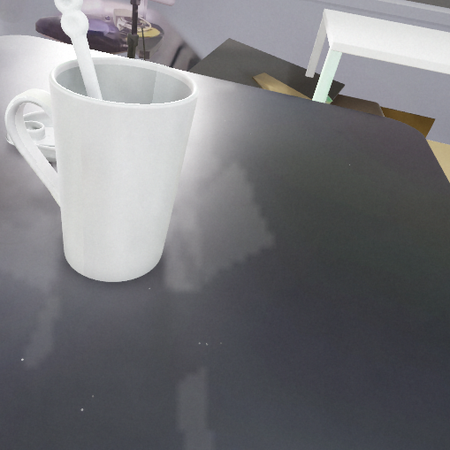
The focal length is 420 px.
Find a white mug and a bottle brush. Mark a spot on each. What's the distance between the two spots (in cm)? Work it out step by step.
White mug: pixel (133, 156), depth ≈ 22.2 cm
Bottle brush: pixel (79, 24), depth ≈ 23.3 cm
Gap across the image ≈ 8.1 cm
Depth gap = 23.3 - 22.2 = 1.1 cm
Straight-line distance = √(gap across the image² + depth gap²) = √(8.1² + 1.1²) = 8.2 cm
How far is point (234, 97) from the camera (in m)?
0.617
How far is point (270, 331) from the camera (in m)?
0.259
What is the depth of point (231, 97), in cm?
61.4
